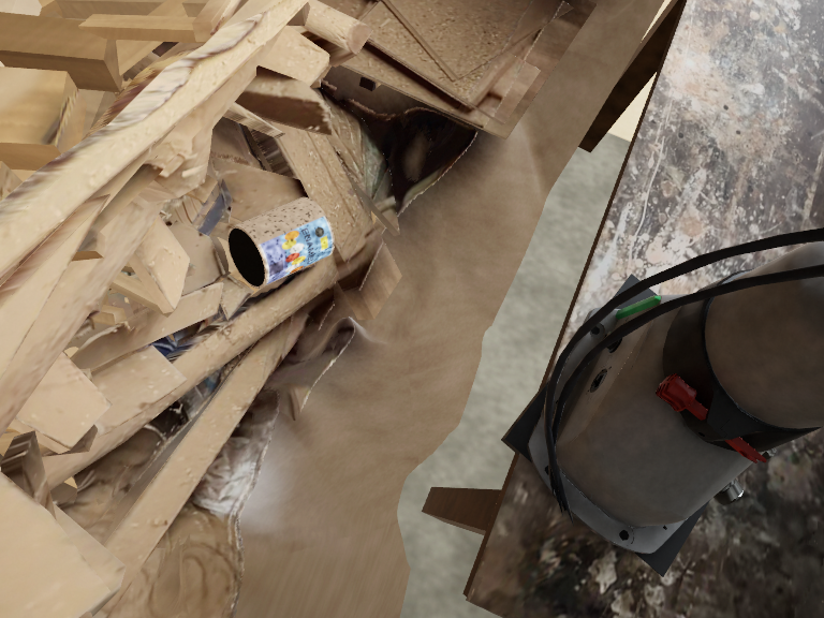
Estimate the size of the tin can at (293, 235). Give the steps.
Actual size ≈ 15.6 cm
Endpoints: (234, 263), (328, 219)
Size in pixels = √((328 − 234)² + (263 − 219)²) = 104 px
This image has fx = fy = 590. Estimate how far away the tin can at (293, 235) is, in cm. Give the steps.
Distance from the camera = focal length × actual size / size in pixels = 590 × 15.6 / 104 = 88.5 cm
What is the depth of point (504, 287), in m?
1.234
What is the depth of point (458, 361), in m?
1.179
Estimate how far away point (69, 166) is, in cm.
43.9
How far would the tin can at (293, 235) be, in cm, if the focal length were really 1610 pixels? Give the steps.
Distance from the camera = focal length × actual size / size in pixels = 1610 × 15.6 / 104 = 241.5 cm
